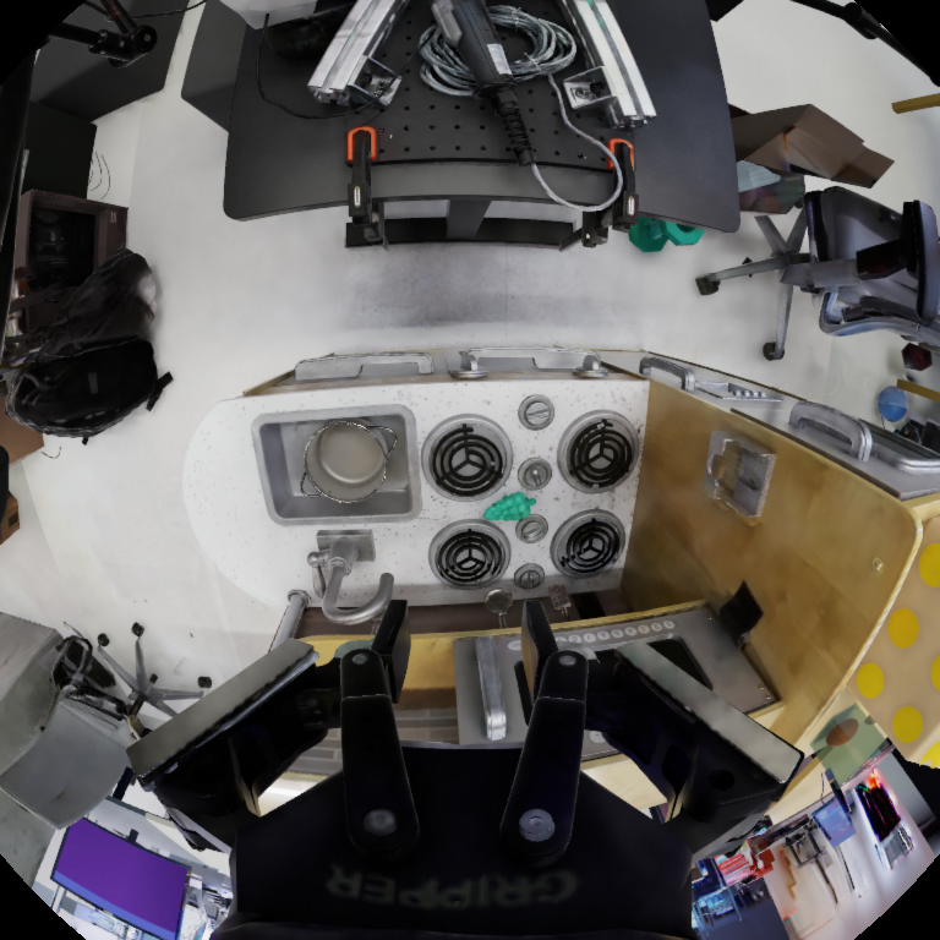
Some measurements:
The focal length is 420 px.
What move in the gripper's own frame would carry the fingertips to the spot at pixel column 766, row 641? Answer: right: 304 mm; down: 147 mm; forward: 151 mm
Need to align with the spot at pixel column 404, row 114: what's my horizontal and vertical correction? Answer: left: 64 mm; up: 379 mm
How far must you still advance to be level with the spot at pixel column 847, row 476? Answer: about 92 mm
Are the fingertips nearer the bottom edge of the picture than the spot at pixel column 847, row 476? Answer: yes
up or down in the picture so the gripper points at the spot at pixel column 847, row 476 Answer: up
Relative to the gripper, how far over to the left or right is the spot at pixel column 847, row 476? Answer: right: 302 mm
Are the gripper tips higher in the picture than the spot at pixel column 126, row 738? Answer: yes
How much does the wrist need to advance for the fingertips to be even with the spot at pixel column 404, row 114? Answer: about 223 mm
